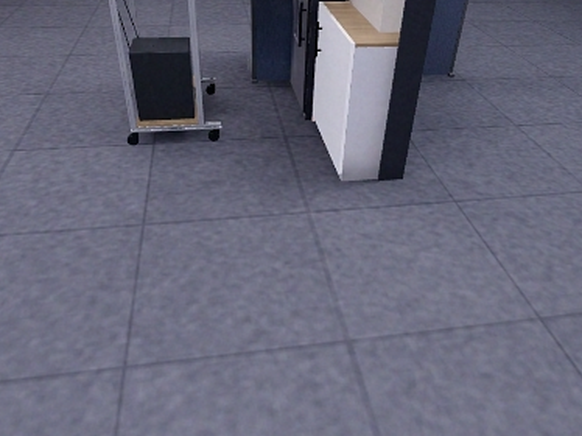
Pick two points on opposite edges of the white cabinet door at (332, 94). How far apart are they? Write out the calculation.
True size ≈ 47.8 cm
Endpoints: (331, 160), (335, 18)
Size in the image = √((335 - 331)² + (160 - 18)²) = 142 px
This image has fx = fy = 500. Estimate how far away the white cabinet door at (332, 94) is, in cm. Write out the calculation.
Depth = focal length · true size / size in the image = 500 · 47.8 / 142 = 168.3 cm
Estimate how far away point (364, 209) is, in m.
1.599
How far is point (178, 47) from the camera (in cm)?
176.2
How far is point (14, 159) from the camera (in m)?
1.767
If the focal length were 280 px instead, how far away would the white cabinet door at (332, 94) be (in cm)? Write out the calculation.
Depth = focal length · true size / size in the image = 280 · 47.8 / 142 = 94.3 cm
